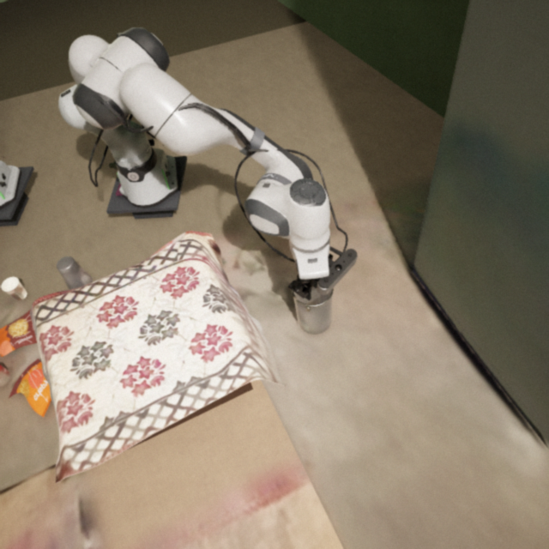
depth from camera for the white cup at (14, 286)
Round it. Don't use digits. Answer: One hundred forty-eight centimetres
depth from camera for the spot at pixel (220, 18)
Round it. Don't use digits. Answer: Two hundred thirty-seven centimetres
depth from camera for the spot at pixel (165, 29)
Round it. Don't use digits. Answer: Two hundred thirty-seven centimetres
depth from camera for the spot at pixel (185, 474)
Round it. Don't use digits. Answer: One hundred twelve centimetres
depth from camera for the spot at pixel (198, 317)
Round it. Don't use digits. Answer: One hundred twenty centimetres
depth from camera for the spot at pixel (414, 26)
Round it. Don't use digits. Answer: One hundred sixty-eight centimetres
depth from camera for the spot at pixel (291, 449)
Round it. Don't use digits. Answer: One hundred thirteen centimetres
